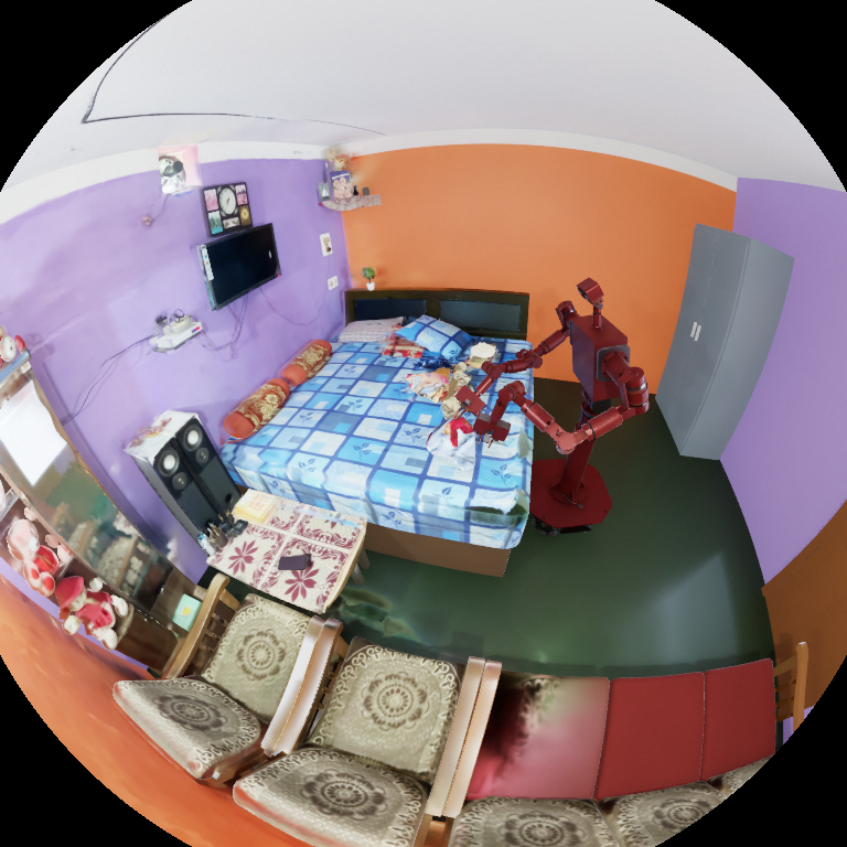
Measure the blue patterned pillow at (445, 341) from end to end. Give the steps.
Physical size ≈ 51.5 cm
Endpoints: (410, 323), (465, 351)
Size in the image = √((465 - 410)² + (351 - 323)²) = 62 px
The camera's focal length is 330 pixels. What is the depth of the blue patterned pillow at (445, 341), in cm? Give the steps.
Distance = focal length × physical size / size in the image = 330 × 51.5 / 62 = 274.1 cm
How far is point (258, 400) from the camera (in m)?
2.066
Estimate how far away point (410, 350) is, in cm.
259.4
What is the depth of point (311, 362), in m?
2.520
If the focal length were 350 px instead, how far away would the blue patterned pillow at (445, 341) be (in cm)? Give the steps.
Distance = focal length × physical size / size in the image = 350 × 51.5 / 62 = 290.7 cm
